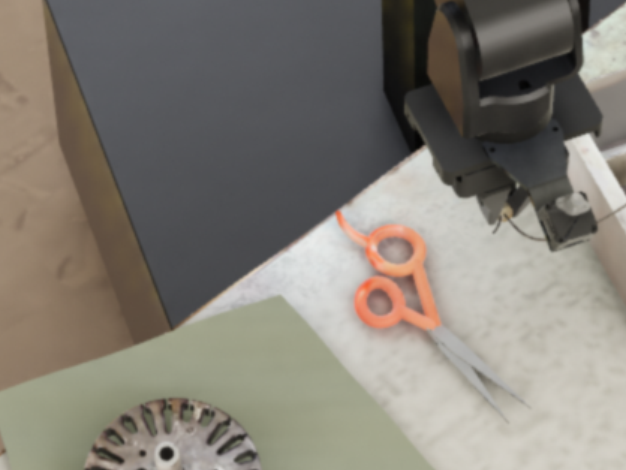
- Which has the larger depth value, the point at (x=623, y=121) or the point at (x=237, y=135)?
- The point at (x=237, y=135).
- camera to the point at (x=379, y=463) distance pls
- 2.55 m.
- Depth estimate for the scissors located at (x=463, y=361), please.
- 2.60 m.
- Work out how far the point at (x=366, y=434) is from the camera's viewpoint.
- 2.57 m.
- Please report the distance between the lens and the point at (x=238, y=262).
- 3.30 m.
